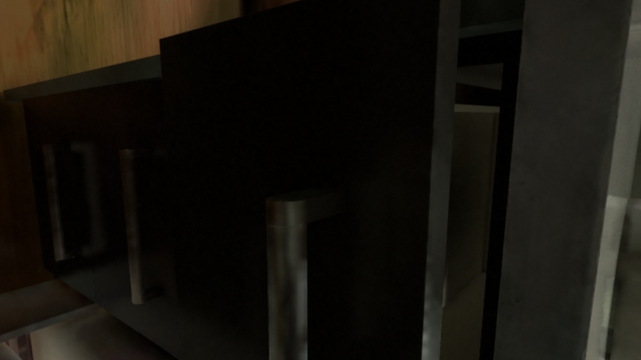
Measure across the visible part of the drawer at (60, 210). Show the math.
Actual size ~ 31.0 cm
Edge pixels: (48, 95), (68, 284)
Size in pixels = sqrt((68 - 48)**2 + (284 - 95)**2) = 190 px
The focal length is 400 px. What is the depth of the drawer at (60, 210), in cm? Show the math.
Distance from the camera = focal length * actual size / size in pixels = 400 * 31.0 / 190 = 65.3 cm
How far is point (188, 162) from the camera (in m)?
0.216
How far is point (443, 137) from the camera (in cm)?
13.3
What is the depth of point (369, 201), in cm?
14.5
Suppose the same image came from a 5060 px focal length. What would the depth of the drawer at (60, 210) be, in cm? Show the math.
Distance from the camera = focal length * actual size / size in pixels = 5060 * 31.0 / 190 = 825.6 cm
